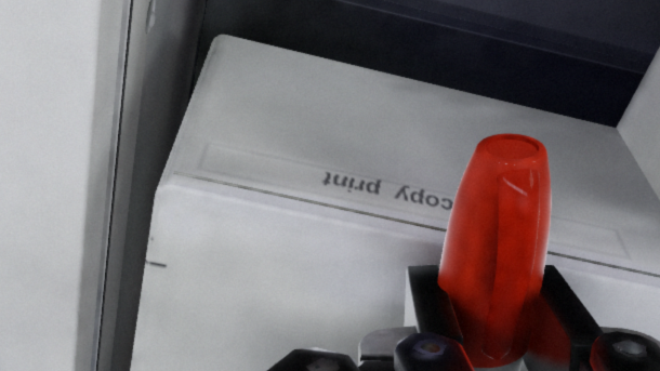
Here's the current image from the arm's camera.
Prompt: Please report the distance between the lens and the surface at x=275, y=211. No need to be exact.
Response: 17 centimeters

Prompt: How long would a straight line from the surface at x=152, y=70 to the surface at x=68, y=319 be? No need to be exact.
Response: 9 centimeters

Prompt: which one is more distant the surface at x=152, y=70 or the surface at x=108, y=56
Response: the surface at x=152, y=70

Prompt: Can you tell how far the surface at x=252, y=58 is from the camera? No need to be exact.
Response: 23 centimeters

Prompt: What is the distance between the camera and the surface at x=246, y=93? No need to be exact.
Response: 21 centimeters

Prompt: Compute the norm of the vector from the surface at x=252, y=58 to the surface at x=246, y=93. No need to be exact.
Response: 2 centimeters

Prompt: Report the depth value at the surface at x=68, y=319. No need to be exact.
Response: 21 centimeters

